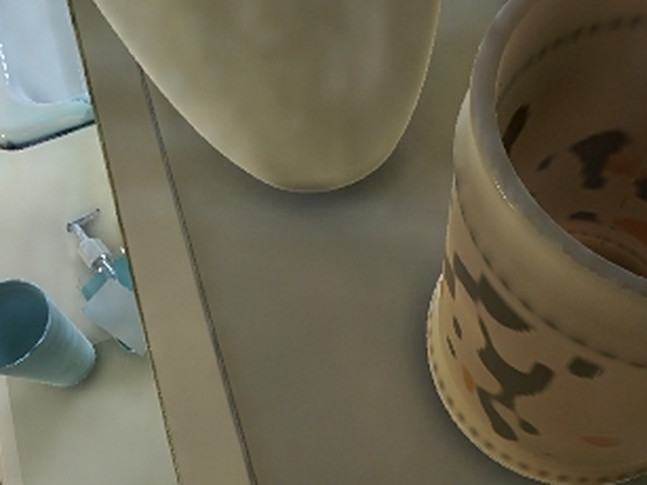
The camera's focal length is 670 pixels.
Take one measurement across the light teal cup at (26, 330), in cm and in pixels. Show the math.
Real size ~ 8.7 cm
Edge pixels: (17, 377), (36, 285)
Size in the image = sqrt((36 - 17)**2 + (377 - 285)**2) = 94 px
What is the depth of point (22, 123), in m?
0.85
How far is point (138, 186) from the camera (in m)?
0.23
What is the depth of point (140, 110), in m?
0.24
